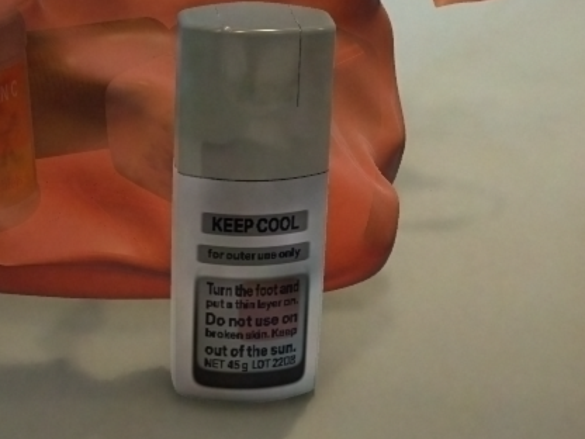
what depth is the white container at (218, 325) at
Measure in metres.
0.698 m
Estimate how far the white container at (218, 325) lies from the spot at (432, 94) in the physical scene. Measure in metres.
0.308 m
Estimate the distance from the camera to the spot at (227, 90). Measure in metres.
0.670 m
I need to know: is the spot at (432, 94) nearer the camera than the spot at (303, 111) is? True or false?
false
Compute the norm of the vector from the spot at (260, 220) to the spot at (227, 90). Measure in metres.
0.042 m
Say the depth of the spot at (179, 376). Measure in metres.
0.708 m
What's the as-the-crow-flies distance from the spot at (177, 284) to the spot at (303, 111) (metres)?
0.067 m
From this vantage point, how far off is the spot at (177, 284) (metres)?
0.697 m
